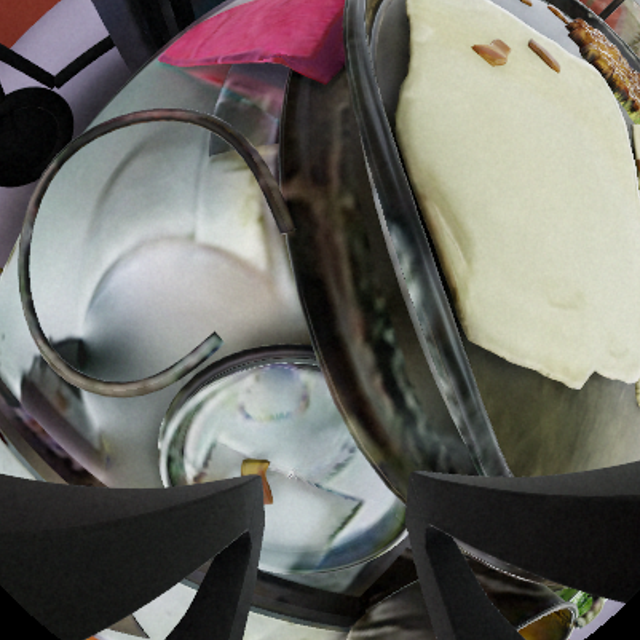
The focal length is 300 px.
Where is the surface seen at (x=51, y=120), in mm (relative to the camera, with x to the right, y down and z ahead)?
(-1063, -737, 644)

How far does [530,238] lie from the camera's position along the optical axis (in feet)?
0.333

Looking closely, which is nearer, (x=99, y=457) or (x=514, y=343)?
(x=514, y=343)

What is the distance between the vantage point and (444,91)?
10.1 cm

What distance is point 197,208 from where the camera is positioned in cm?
16.1

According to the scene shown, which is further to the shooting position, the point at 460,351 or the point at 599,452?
the point at 599,452

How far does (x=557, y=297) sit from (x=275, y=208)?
4.94 inches

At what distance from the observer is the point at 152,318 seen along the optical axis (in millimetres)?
157

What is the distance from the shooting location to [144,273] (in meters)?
0.157

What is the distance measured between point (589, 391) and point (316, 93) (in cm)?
21.2

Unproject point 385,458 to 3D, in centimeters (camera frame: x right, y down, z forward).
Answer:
(2.6, 5.6, 11.1)

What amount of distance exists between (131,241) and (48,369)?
0.113 meters

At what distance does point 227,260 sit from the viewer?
162 mm

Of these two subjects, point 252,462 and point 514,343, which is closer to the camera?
point 514,343

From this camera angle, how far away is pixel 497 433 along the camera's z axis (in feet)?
0.350

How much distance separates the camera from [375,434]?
0.114 metres

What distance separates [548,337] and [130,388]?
17.3cm
